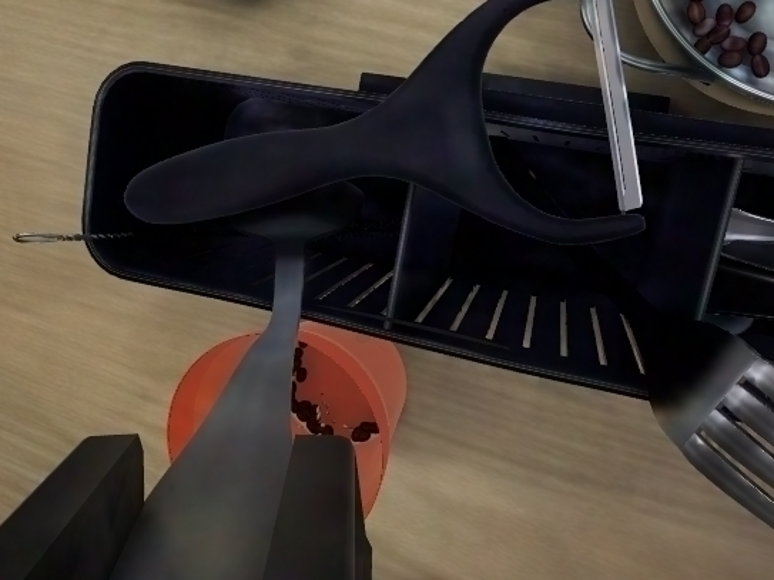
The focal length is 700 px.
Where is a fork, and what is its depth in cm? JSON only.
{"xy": [682, 399], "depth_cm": 15.1}
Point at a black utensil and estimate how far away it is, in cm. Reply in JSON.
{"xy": [261, 168], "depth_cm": 17.3}
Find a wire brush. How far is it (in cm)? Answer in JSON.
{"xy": [53, 237], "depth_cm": 19.3}
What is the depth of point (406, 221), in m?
0.175
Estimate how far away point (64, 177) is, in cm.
33.2
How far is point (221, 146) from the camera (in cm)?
18.0
